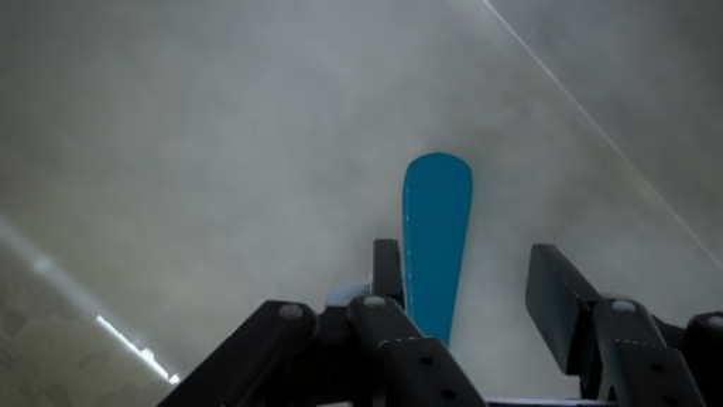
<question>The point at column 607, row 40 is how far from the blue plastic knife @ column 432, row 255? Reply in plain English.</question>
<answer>Going straight from the blue plastic knife @ column 432, row 255 to the point at column 607, row 40 covers 86 mm.</answer>
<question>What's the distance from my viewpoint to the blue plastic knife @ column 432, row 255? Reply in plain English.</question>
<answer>The image puts the blue plastic knife @ column 432, row 255 at a depth of 192 mm.</answer>
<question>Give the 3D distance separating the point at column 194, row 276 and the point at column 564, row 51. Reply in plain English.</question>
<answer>Straight-line distance, the point at column 194, row 276 to the point at column 564, row 51: 145 mm.</answer>
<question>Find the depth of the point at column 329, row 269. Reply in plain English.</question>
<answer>The distance between the lens and the point at column 329, row 269 is 197 mm.</answer>
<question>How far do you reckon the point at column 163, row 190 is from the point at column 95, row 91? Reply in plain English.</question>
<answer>The point at column 163, row 190 and the point at column 95, row 91 are 39 mm apart.</answer>
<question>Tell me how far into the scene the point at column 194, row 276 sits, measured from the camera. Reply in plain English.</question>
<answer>The image puts the point at column 194, row 276 at a depth of 196 mm.</answer>
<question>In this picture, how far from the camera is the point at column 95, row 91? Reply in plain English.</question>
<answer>The point at column 95, row 91 sits 185 mm from the camera.</answer>
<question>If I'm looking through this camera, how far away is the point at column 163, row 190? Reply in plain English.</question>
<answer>Seen from the camera, the point at column 163, row 190 lies at a depth of 191 mm.</answer>
